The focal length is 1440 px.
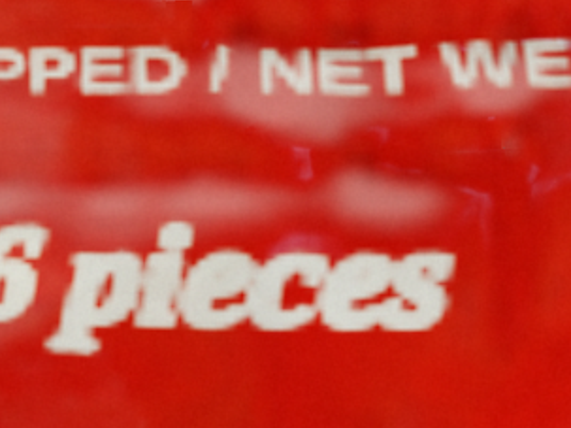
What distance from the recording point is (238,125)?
7.1 centimetres

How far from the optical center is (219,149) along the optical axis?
72 millimetres

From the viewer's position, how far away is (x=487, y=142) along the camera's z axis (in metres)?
0.07

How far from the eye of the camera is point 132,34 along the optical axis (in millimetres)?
73

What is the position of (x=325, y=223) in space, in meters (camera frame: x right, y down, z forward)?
(0.002, 0.000, 0.071)

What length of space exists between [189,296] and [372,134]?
0.040 ft

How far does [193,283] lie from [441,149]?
14 millimetres

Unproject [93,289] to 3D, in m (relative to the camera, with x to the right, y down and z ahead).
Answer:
(-0.010, 0.004, 0.072)

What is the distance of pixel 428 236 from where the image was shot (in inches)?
2.80

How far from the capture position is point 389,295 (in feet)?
0.23

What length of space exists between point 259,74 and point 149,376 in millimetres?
16

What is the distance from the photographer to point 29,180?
75 mm

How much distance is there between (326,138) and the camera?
0.07 m

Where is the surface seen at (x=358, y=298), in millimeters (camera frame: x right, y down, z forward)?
(4, 4, 71)

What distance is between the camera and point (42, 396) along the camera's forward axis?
0.244ft

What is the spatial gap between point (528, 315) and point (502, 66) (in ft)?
0.04

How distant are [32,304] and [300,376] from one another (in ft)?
0.05
